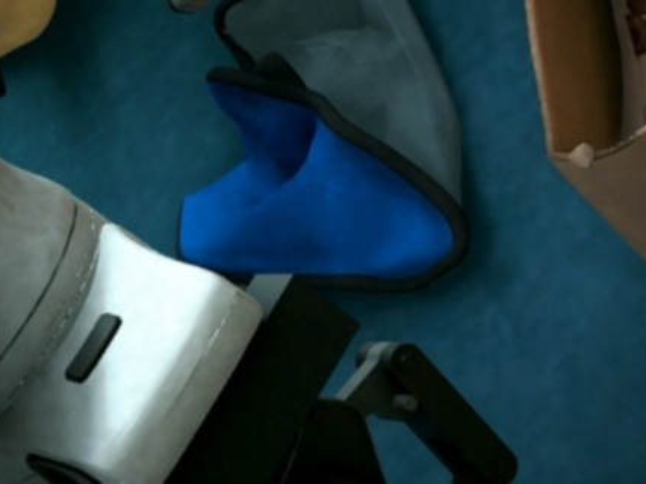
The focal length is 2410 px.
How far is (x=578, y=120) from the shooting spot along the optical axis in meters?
0.872

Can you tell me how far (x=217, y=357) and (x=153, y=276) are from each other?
0.112 ft

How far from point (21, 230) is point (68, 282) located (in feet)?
0.063

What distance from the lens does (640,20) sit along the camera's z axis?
0.912 m

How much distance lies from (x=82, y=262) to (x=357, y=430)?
0.115 metres

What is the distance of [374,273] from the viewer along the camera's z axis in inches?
39.89

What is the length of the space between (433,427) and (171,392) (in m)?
0.148

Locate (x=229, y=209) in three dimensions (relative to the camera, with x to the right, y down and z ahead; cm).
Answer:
(-4.1, -1.4, 104.5)

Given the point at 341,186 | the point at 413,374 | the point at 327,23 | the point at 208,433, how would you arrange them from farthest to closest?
the point at 327,23, the point at 341,186, the point at 413,374, the point at 208,433

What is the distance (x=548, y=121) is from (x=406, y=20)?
23.5 centimetres

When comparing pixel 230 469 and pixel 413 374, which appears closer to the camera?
pixel 230 469

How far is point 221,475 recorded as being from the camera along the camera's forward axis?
64.9 centimetres

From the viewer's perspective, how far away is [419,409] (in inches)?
29.70

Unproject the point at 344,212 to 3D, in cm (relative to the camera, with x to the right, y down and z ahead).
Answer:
(0.9, -1.2, 101.2)

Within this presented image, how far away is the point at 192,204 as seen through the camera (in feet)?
3.520

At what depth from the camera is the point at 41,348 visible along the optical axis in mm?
663

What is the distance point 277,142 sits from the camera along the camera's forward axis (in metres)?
1.070

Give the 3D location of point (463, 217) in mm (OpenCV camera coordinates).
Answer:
(58, -10, 1002)

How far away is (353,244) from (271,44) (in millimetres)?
138

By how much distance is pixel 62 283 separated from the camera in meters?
0.667

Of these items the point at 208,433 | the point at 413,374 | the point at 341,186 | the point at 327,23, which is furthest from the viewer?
the point at 327,23

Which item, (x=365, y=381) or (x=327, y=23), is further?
(x=327, y=23)

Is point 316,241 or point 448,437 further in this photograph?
point 316,241
